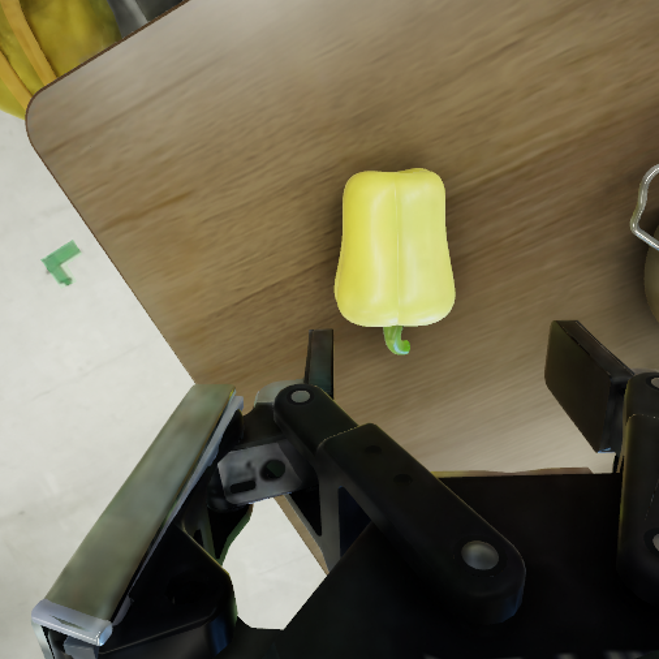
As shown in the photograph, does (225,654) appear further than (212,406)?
No

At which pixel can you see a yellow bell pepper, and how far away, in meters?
(392, 231), 0.190 meters

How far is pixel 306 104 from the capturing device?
0.208 meters

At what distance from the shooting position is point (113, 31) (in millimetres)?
771

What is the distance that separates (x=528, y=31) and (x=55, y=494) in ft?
4.167

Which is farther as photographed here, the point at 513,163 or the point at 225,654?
the point at 513,163

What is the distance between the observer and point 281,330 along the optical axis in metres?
0.246

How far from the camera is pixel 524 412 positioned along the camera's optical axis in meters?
0.263

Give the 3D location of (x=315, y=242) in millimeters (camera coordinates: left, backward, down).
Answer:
(6, -229, -36)

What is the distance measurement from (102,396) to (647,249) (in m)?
1.040

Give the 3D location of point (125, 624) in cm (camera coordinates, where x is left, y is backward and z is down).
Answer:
(2.6, -7.0, 3.8)

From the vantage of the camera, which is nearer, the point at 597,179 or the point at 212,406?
the point at 212,406

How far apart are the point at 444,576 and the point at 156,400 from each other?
107.5cm

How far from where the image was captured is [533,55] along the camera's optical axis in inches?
7.91

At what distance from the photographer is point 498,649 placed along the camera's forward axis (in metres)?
0.067

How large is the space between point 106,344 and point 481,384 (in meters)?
0.916

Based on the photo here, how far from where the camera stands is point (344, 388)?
258 mm

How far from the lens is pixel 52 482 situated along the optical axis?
1.165m
